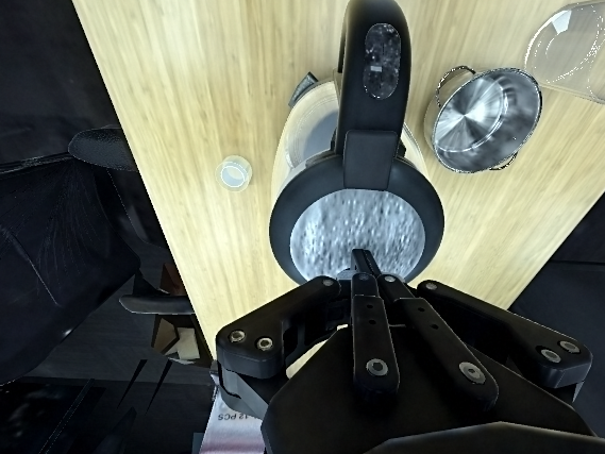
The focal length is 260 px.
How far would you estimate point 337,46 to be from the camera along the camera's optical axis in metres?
0.308

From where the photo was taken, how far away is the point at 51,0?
0.918m

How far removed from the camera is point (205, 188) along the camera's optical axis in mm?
442

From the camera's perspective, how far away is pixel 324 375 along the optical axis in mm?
72

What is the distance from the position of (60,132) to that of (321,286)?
1.582 m

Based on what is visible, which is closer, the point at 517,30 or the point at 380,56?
the point at 380,56

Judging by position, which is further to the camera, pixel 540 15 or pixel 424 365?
pixel 540 15

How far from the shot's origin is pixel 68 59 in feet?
3.342

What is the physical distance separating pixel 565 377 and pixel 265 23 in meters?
0.383

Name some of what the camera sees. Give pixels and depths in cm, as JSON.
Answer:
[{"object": "small translucent round container", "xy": [238, 174], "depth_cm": 42.0}, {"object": "steel pot", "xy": [463, 110], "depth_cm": 33.4}, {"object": "kettle", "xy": [335, 204], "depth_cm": 15.4}]

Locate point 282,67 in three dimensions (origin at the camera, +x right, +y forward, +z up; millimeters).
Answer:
(-24, 327, 201)

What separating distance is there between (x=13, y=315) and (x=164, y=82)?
2.148 feet

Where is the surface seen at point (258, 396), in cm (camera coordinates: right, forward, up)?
(-1.2, 7.4, -4.9)

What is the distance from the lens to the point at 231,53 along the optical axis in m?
0.323

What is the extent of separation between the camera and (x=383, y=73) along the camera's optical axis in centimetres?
12.6

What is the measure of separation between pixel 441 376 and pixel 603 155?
1.704ft

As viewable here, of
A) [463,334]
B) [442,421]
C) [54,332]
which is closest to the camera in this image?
[442,421]

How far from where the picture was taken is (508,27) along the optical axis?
0.925 feet
